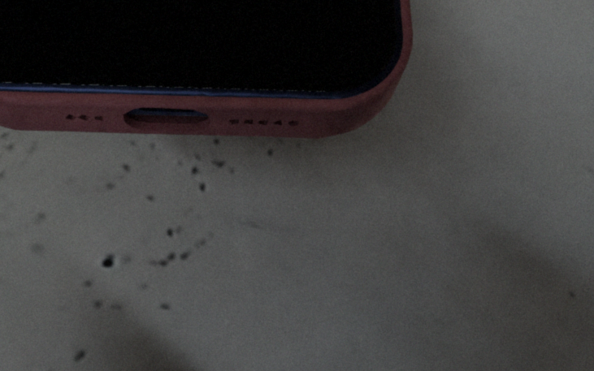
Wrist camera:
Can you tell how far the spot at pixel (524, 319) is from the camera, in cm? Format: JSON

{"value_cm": 18.2}

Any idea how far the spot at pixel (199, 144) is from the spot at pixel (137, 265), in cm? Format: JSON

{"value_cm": 3.6}

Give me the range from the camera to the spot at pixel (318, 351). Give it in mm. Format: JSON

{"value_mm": 174}

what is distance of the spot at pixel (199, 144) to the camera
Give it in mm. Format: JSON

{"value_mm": 192}

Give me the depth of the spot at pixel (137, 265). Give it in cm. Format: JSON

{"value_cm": 17.8}

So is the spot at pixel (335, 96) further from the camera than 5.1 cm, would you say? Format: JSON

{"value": true}

